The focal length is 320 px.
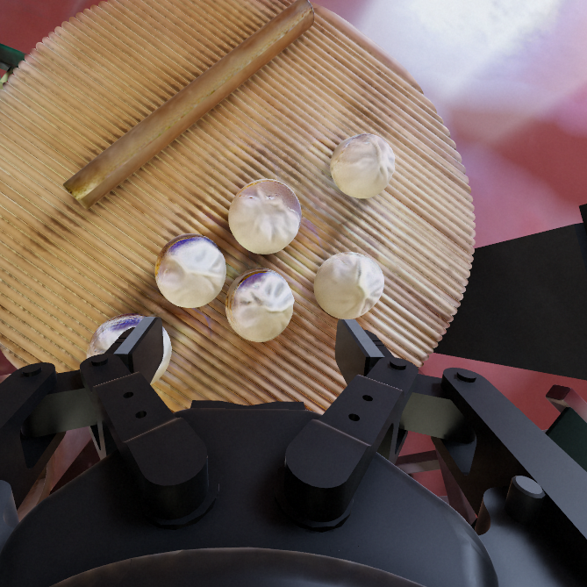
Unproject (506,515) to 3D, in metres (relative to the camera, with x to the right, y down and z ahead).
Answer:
(0.041, 0.043, 0.074)

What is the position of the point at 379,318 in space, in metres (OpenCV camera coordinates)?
(0.079, 0.020, 0.337)

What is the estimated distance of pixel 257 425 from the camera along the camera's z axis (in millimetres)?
80

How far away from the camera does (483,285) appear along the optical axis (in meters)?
0.421

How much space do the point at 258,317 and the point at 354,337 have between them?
137 millimetres

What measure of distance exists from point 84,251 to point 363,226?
270 millimetres

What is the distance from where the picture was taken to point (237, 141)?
30.7 centimetres

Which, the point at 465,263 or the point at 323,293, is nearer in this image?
the point at 323,293

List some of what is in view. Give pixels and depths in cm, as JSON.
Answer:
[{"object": "dumpling", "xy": [365, 171], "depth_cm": 29.8}, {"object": "wooden rolling pin", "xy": [275, 40], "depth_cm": 30.2}]

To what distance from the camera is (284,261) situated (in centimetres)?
31.2

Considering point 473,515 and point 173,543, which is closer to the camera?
point 173,543

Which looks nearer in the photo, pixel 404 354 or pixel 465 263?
pixel 404 354

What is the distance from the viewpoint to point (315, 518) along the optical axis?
0.192 ft

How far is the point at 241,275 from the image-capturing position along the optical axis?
27.9 centimetres

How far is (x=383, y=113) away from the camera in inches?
14.08

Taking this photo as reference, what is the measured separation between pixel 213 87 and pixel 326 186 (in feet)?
0.468

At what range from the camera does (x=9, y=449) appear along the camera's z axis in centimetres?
7.1

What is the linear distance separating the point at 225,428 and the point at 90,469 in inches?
1.16
